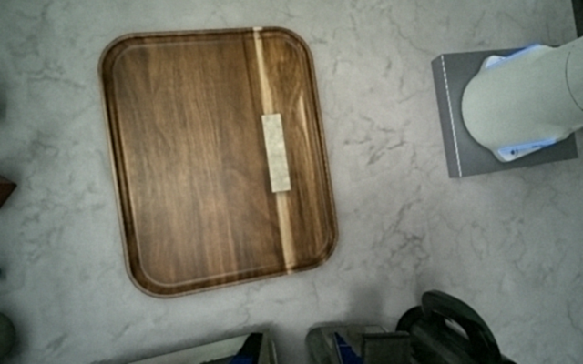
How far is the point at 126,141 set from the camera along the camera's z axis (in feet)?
1.270

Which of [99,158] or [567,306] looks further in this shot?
[567,306]

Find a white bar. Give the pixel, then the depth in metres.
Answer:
(274,156), 0.410 metres

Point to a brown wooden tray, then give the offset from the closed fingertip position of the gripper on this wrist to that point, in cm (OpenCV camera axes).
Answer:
(191, 237), offset (-15.7, -0.9, 24.7)

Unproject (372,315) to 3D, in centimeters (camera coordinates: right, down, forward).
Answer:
(13.9, 23.0, 44.7)

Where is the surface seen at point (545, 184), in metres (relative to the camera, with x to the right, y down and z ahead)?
(0.503, 0.005, 0.514)

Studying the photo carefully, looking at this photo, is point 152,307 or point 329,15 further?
point 329,15

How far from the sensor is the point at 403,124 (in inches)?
18.41

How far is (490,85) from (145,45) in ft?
1.784

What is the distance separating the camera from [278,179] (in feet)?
1.345

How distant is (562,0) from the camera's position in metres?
0.535

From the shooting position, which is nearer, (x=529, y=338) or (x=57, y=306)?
(x=57, y=306)

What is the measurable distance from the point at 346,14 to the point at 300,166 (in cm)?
28.5

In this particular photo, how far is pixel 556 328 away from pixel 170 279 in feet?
2.375

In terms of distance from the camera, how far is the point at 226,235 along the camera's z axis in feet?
1.333

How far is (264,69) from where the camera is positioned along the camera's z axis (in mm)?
424

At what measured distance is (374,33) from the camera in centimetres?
46.4

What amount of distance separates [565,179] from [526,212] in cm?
11.4

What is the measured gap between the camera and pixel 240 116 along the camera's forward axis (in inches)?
16.35
